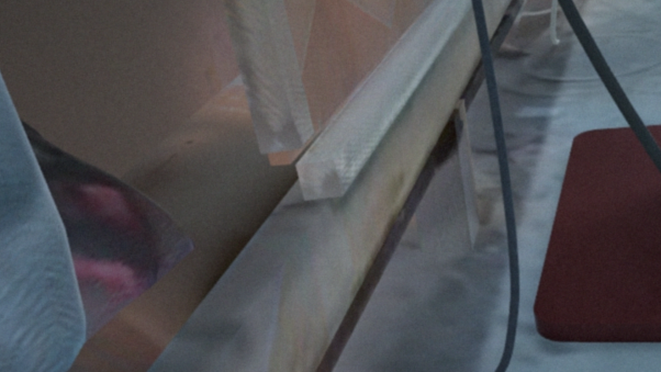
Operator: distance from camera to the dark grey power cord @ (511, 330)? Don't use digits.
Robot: Eight hundred twenty-seven millimetres
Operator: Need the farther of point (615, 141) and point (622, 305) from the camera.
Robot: Point (615, 141)
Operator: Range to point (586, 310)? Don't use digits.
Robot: Nine hundred ten millimetres
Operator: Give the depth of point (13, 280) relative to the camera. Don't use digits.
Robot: Three hundred seventy-two millimetres
